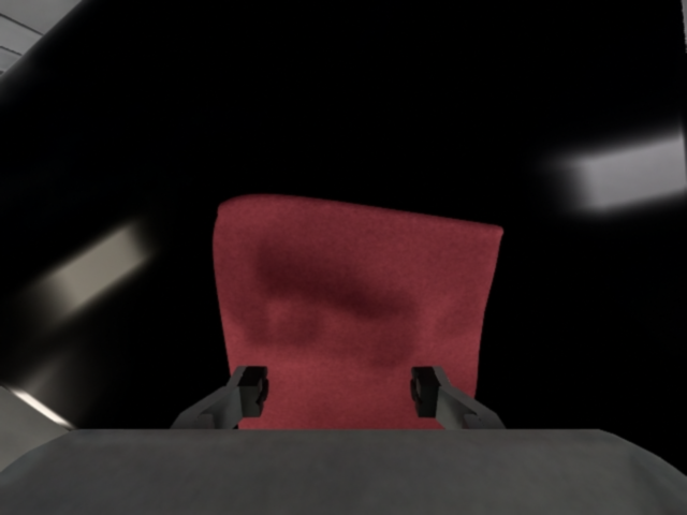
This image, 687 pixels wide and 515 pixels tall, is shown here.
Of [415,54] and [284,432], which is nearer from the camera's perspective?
[284,432]

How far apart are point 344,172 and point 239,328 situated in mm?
104

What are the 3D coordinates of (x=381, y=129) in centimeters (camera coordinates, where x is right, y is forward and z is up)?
(1.9, 13.7, 6.3)

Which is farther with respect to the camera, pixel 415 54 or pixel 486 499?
pixel 415 54

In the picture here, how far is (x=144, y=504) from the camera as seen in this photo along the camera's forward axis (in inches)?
2.87

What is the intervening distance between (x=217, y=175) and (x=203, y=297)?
0.234ft

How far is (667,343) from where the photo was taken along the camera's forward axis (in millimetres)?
181

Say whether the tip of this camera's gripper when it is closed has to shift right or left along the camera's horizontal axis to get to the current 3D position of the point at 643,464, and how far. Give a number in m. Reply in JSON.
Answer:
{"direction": "right", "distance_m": 0.090}

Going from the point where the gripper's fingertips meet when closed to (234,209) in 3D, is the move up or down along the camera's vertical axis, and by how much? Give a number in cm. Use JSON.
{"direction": "up", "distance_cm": 8.6}

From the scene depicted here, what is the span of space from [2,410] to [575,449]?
1142 mm

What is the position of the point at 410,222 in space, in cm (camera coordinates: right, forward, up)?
(3.4, 14.3, 1.8)

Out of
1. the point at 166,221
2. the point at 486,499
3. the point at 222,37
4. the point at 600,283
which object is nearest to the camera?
the point at 486,499

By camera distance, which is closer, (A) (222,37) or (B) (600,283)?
(A) (222,37)

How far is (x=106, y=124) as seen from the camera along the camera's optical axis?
13.4 centimetres

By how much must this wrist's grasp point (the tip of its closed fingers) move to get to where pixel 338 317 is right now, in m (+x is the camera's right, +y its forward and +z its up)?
(-0.001, 0.004, 0.030)

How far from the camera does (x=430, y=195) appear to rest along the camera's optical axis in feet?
0.494

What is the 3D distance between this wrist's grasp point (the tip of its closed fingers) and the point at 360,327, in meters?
0.027

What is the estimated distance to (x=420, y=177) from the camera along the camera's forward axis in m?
0.147

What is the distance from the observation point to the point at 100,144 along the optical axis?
136mm

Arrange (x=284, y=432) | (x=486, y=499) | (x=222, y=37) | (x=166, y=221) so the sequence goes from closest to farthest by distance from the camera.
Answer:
(x=486, y=499) → (x=284, y=432) → (x=222, y=37) → (x=166, y=221)

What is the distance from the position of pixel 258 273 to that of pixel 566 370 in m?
0.218

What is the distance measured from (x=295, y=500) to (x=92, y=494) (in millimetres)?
55

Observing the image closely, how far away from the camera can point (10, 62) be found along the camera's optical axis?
0.754ft

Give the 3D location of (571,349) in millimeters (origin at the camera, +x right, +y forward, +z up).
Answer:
(154, 189, -62)

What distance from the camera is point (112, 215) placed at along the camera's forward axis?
14.5cm

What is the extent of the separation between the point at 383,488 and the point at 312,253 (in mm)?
97

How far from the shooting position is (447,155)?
142mm
